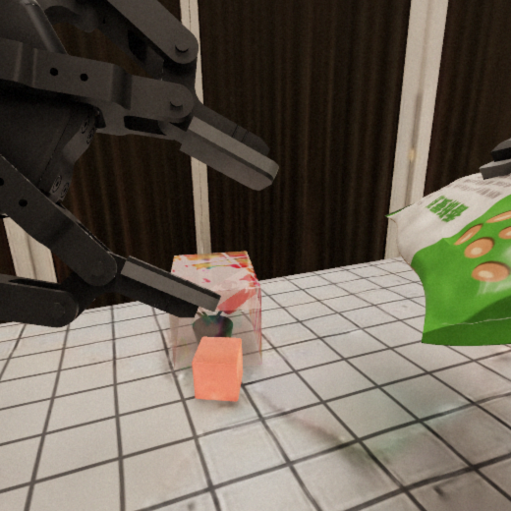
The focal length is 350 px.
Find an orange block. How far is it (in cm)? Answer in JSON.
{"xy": [210, 362], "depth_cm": 25.1}
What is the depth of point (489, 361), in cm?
28.7
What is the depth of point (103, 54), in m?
0.73
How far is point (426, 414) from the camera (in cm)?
23.5
